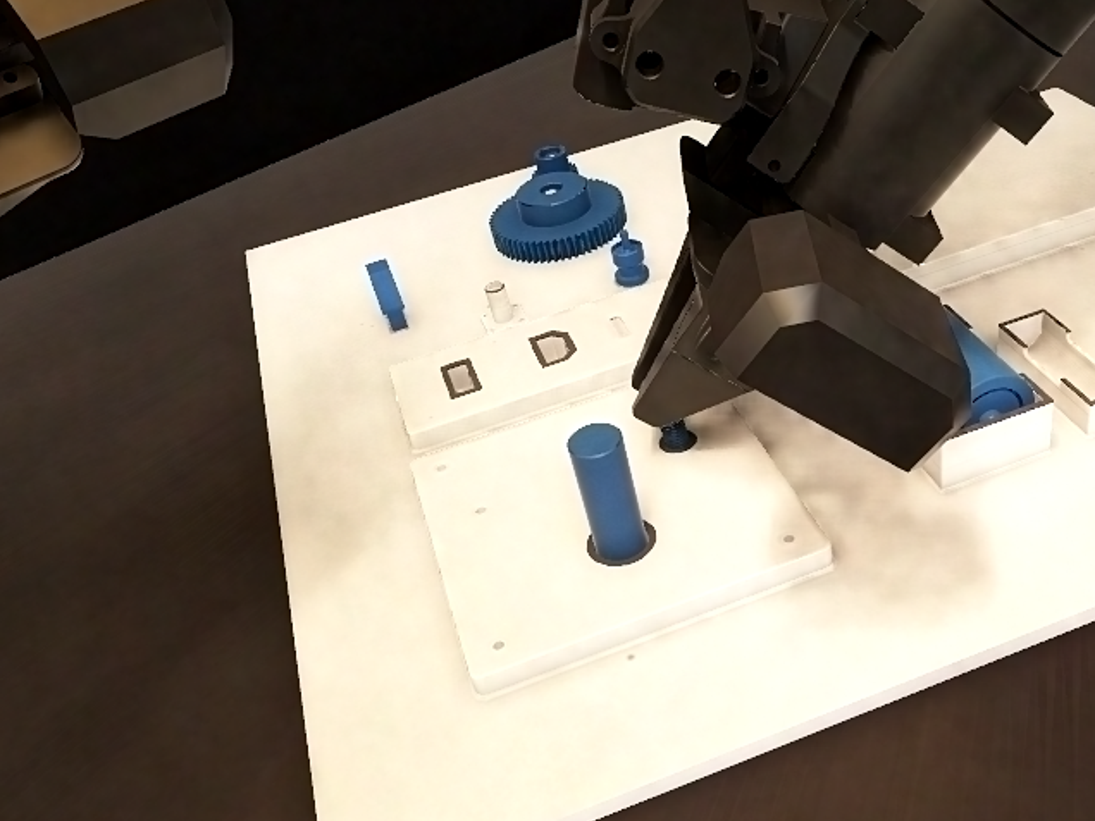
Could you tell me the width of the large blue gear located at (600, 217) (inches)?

Roughly 2.4 inches.

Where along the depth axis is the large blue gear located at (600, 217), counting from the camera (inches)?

It's about 19.9 inches away.

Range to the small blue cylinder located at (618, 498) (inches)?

The camera is 12.8 inches from the small blue cylinder located at (618, 498).

